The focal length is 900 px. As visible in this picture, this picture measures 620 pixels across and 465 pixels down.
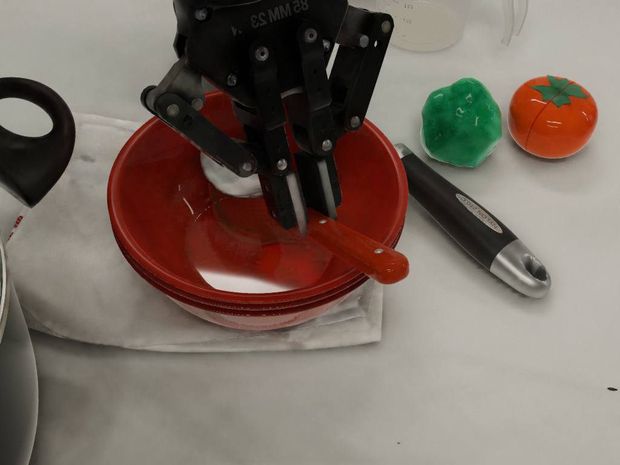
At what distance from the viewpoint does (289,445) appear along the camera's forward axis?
0.463 metres

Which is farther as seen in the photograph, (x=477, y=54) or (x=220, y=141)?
(x=477, y=54)

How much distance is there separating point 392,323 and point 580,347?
0.349ft

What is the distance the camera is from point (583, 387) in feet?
1.609

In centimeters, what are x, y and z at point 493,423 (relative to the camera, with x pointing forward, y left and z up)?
(47.5, -9.7, -10.1)

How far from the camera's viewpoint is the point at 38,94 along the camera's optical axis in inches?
18.40

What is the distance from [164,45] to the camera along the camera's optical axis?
679mm

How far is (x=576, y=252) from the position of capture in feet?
1.817

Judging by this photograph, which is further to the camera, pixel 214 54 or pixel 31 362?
pixel 31 362

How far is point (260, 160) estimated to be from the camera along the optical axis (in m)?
0.431

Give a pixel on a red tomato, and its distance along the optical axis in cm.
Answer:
(534,124), 58.1 cm

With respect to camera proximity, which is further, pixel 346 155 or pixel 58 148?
pixel 346 155

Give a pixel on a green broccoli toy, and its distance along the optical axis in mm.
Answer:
(458,126), 574 mm

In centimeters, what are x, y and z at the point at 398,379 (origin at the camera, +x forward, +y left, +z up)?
(49.1, -4.8, -8.0)

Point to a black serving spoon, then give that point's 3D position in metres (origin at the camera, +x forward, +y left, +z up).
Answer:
(462,222), at (0.534, -0.091, 0.006)

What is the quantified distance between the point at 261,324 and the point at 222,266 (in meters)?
0.061

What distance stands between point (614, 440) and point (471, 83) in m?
0.236

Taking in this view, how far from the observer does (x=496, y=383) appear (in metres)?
0.491

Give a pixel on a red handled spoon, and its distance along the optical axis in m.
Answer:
(381,265), 0.398 m

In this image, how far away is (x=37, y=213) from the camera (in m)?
0.543
